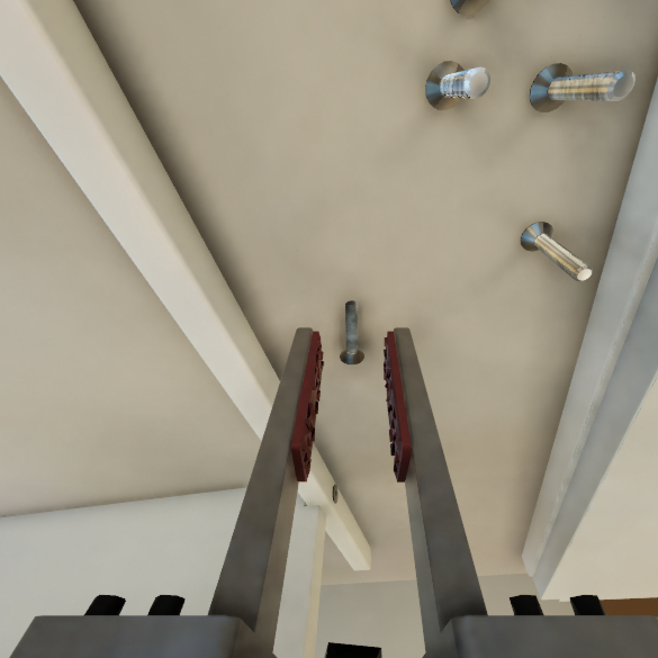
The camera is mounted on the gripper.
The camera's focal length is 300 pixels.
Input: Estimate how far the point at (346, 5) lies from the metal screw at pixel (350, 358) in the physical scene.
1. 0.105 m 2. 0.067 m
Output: 1
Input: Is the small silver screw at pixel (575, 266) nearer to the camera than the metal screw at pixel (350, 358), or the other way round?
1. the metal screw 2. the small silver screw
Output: 2
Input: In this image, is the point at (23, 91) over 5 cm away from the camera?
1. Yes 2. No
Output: 1
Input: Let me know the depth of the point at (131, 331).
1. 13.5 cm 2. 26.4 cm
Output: 1
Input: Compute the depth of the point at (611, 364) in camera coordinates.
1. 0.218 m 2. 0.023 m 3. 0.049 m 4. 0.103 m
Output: 4
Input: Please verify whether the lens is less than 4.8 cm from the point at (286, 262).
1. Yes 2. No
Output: 2
